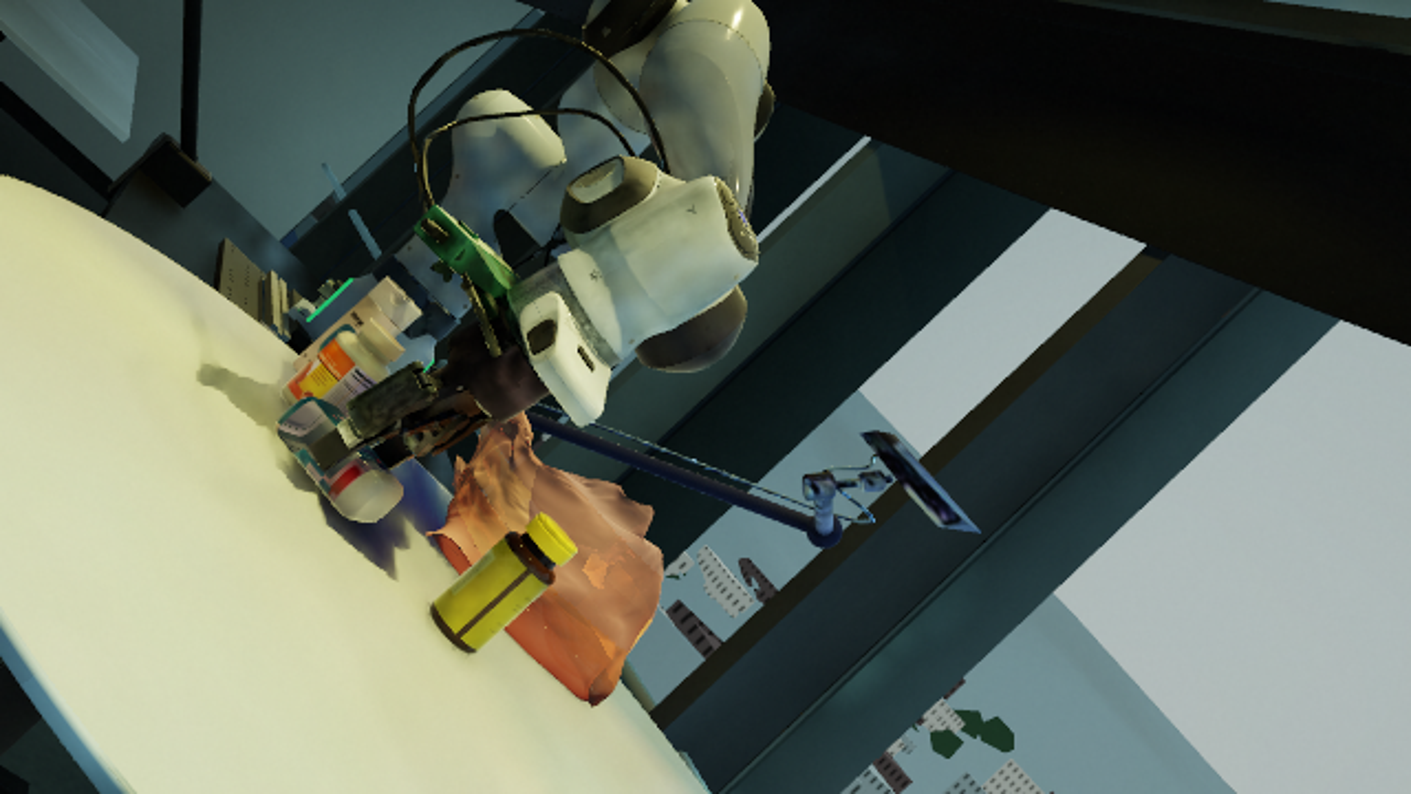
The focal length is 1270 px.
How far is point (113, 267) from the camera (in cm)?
91.7
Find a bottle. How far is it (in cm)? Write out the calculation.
Position in the image: (530, 574)
Edges: (445, 635), (539, 549)
Span in pixels = √((539 - 445)² + (635 - 549)²) = 127 px
Actual span ≈ 8.9 cm
Depth = focal length × actual span / span in pixels = 1270 × 8.9 / 127 = 89.0 cm
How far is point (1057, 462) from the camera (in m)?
2.172
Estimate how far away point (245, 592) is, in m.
0.663
